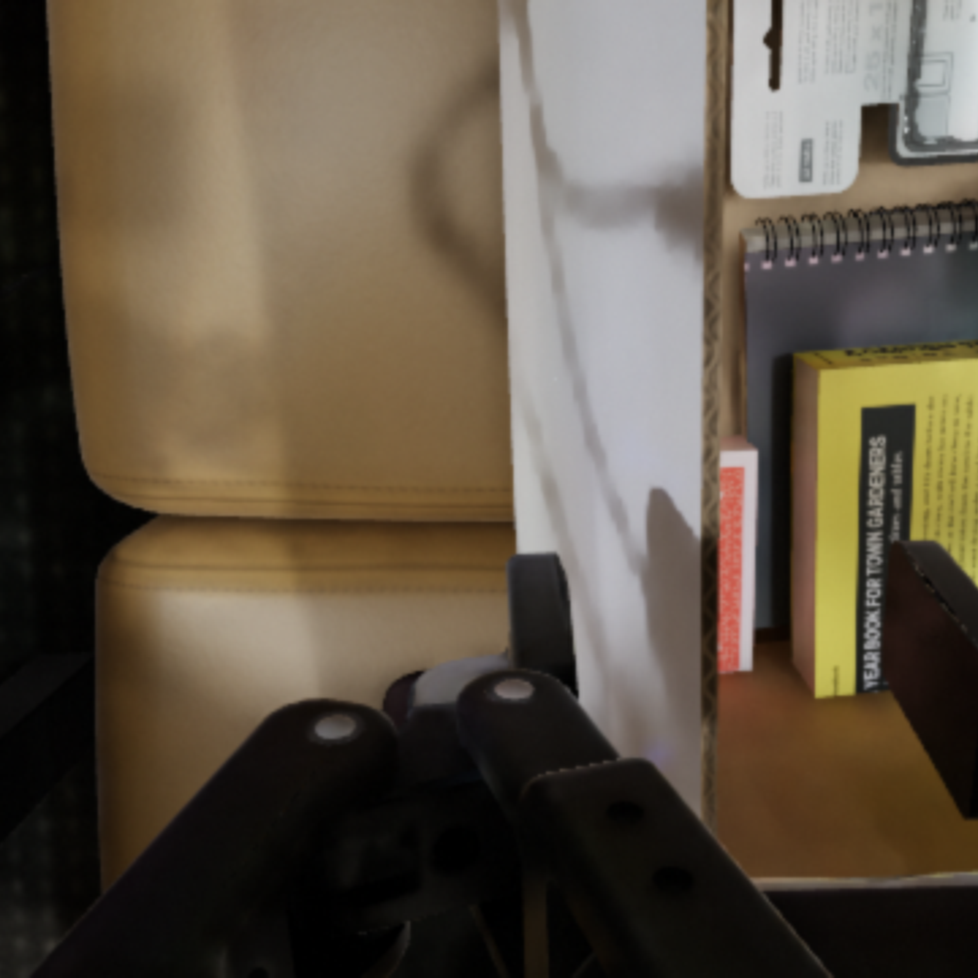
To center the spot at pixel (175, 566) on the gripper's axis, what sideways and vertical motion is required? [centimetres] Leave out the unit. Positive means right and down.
-16.7, 12.0

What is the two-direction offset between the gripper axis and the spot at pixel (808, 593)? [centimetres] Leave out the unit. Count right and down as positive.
7.9, 11.1

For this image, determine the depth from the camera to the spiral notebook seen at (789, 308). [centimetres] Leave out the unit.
42.9

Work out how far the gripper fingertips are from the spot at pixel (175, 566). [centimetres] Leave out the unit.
36.2

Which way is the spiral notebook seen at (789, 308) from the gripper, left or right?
right

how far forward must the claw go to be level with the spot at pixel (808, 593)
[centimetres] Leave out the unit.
24.4

